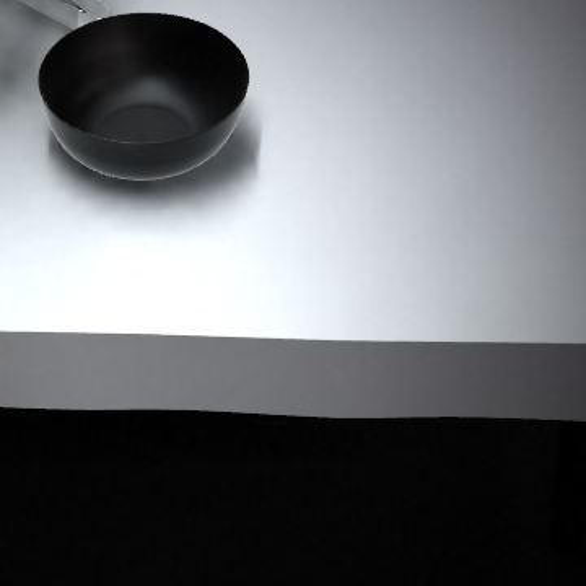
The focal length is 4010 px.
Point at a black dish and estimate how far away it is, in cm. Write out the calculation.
Location: (142, 65)
Endpoints: (41, 96), (245, 96)
Span in pixels = 245 − 41 = 204 px
True span ≈ 16.5 cm
Distance = focal length × true span / span in pixels = 4010 × 16.5 / 204 = 324.3 cm
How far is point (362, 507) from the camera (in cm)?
399.6
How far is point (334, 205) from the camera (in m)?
3.194
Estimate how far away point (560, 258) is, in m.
3.139
